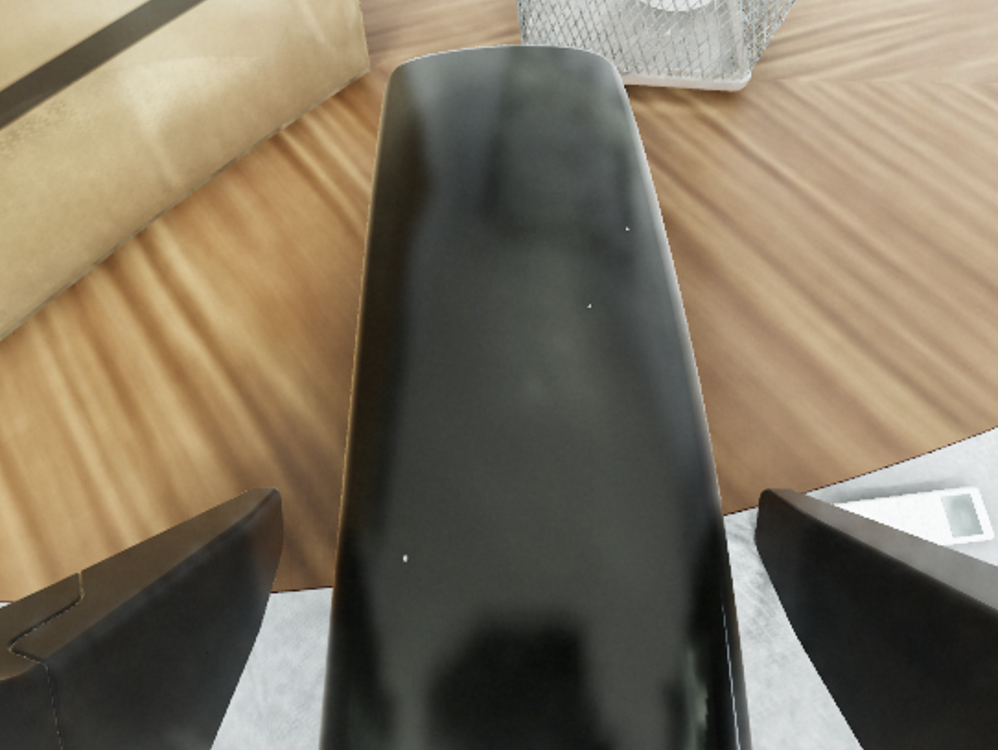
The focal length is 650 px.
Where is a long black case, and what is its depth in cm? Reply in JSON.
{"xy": [466, 605], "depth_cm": 9.1}
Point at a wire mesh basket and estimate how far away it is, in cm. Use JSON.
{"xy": [667, 48], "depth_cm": 19.6}
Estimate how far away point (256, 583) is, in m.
0.093
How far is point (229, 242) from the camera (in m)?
0.168
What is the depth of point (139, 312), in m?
0.158
